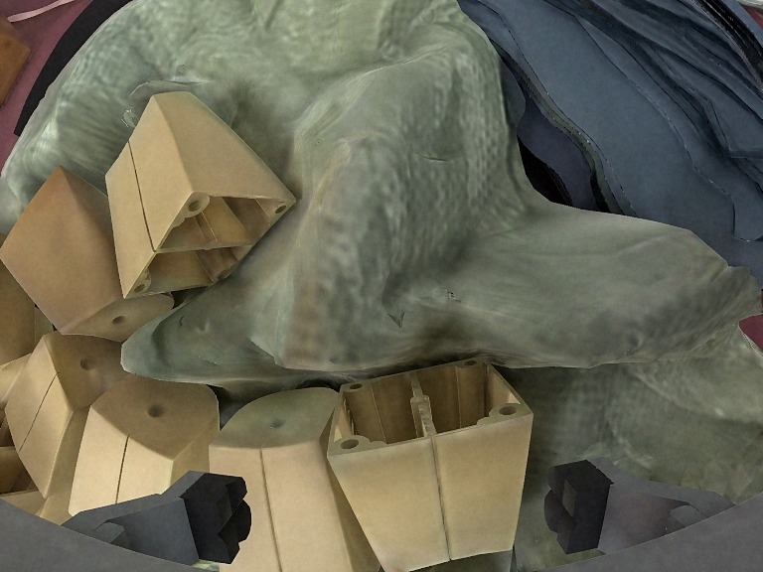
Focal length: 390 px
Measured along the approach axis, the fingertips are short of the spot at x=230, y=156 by 4 cm.
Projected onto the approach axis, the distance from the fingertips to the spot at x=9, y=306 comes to 4 cm.
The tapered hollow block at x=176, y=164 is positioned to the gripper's left.
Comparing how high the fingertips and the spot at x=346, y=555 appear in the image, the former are higher.
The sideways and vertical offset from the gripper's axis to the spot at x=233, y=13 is 7 cm left and 18 cm up.
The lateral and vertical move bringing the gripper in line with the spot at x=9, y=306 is 19 cm left and 4 cm up.
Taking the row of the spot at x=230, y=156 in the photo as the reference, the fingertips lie below it.
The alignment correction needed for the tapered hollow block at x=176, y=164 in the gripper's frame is 7 cm left and 9 cm up.
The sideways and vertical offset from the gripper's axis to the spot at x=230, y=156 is 6 cm left and 10 cm up.
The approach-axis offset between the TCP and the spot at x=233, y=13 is 5 cm.
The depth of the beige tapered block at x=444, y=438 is 9 cm.
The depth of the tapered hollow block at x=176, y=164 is 11 cm.
